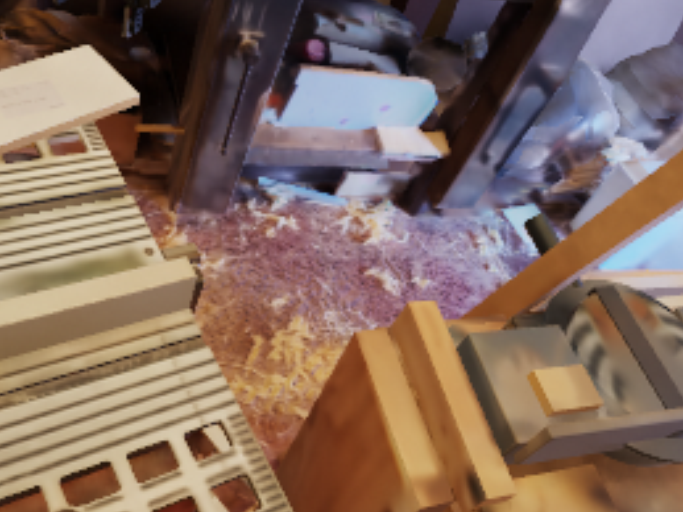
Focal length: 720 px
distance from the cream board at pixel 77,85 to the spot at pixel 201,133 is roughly 781 mm
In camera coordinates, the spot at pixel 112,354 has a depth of 696 mm.
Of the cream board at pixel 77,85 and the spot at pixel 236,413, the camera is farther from the cream board at pixel 77,85.
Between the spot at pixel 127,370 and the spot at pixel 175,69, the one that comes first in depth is the spot at pixel 127,370.
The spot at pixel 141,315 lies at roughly 723 mm from the camera.
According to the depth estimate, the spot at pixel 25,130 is 821 mm from the camera.
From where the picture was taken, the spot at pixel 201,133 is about 1676 mm away.
